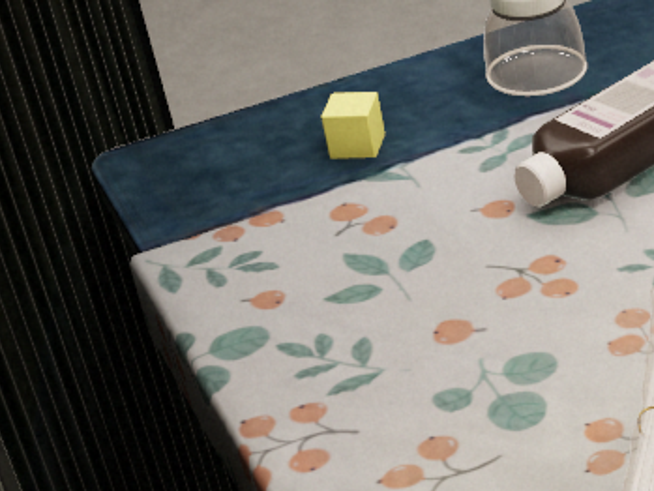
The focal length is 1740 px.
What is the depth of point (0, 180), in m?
1.155
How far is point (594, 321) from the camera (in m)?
1.039
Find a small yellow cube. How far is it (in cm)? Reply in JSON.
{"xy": [358, 126], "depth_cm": 120.6}
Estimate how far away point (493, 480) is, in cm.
93.3
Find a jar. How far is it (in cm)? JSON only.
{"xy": [529, 57], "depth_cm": 124.7}
